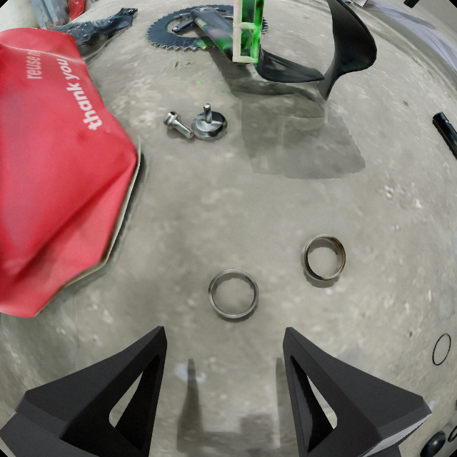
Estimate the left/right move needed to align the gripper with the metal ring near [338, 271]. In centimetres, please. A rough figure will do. 8 centimetres to the right
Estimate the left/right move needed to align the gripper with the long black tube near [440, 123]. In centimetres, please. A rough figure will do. 31 centimetres to the right
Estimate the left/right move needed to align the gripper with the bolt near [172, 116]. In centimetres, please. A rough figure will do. 5 centimetres to the left
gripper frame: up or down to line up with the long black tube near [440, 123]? up
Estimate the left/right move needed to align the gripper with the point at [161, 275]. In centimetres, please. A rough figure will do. 5 centimetres to the left
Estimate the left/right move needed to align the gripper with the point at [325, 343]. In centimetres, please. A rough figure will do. 8 centimetres to the right
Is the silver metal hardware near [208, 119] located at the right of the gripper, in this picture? no
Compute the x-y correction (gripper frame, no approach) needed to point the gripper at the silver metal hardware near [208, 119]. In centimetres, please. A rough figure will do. 2 centimetres to the left, then 12 centimetres up
